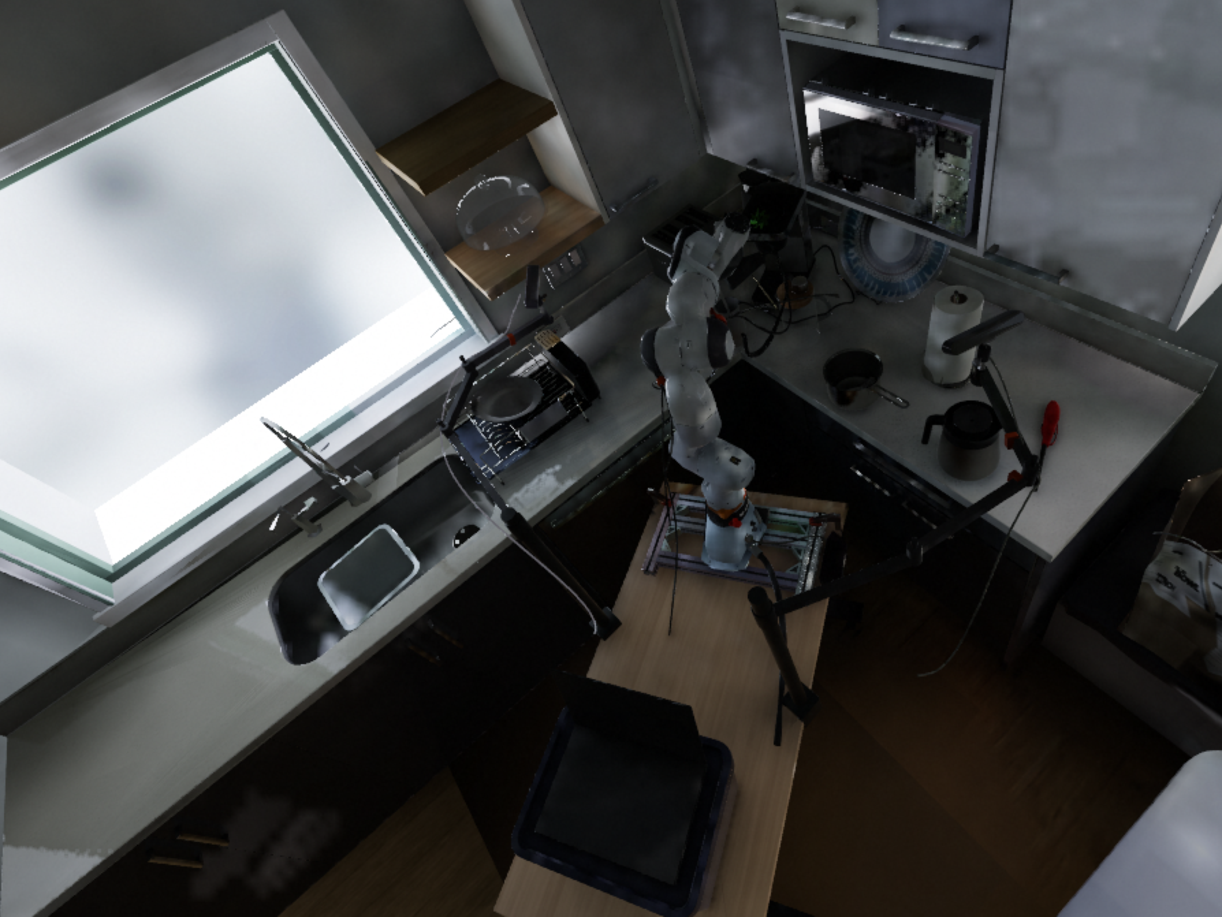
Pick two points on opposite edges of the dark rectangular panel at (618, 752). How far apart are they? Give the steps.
Real span ≈ 34.9 cm
Edge pixels: (591, 853), (635, 691)
Span in pixels = √((635 - 591)² + (853 - 691)²) = 168 px
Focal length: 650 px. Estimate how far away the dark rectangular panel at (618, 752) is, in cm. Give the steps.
Distance from the camera = focal length · real span / span in pixels = 650 · 34.9 / 168 = 135.0 cm
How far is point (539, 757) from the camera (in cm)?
244.5
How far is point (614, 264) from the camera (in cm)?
249.6
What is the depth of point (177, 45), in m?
1.455
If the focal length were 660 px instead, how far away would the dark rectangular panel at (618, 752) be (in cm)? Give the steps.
Distance from the camera = focal length · real span / span in pixels = 660 · 34.9 / 168 = 137.1 cm
